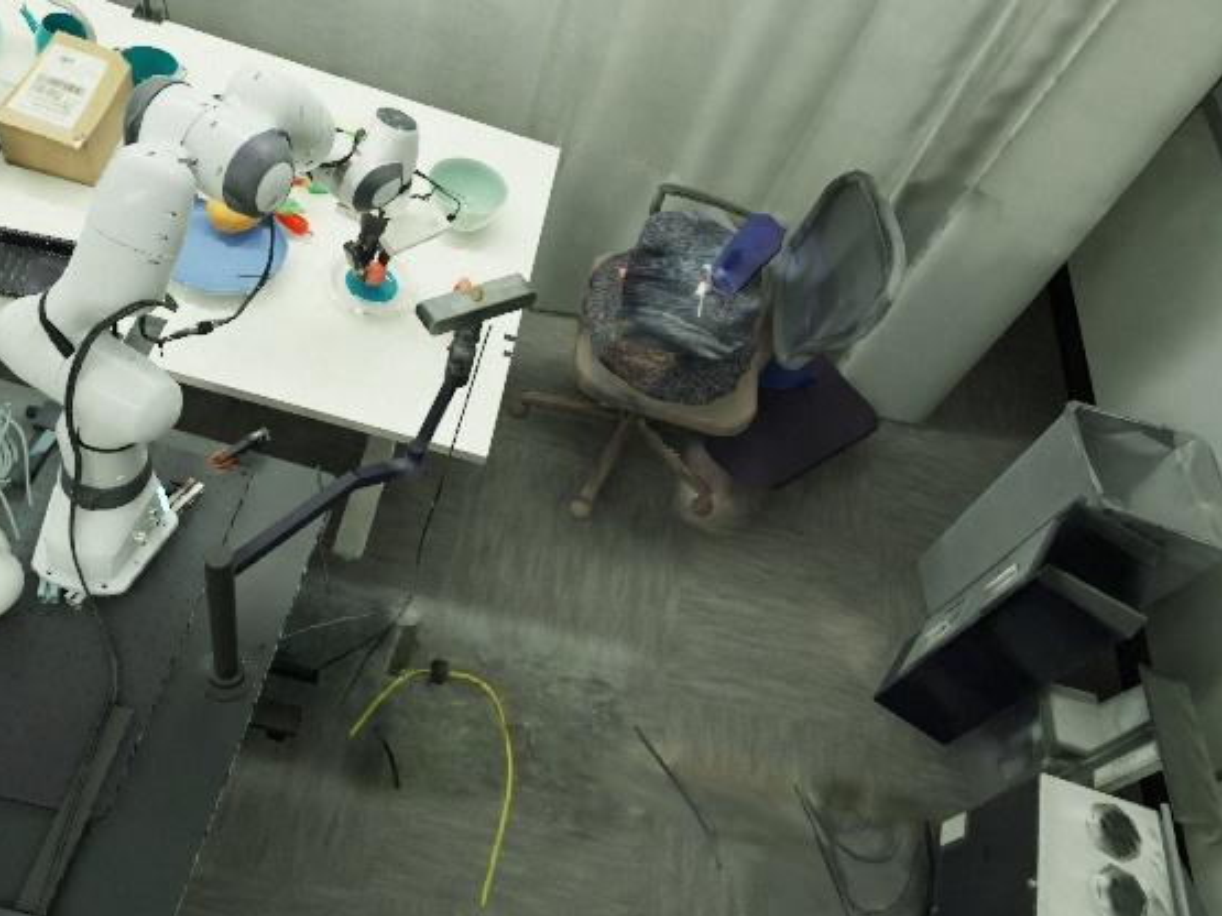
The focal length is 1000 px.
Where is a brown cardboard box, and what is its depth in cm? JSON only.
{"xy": [69, 82], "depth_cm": 183.7}
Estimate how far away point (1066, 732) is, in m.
2.282
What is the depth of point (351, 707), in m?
2.287
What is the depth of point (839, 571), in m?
2.888
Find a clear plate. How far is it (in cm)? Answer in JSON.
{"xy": [342, 291], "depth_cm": 190.8}
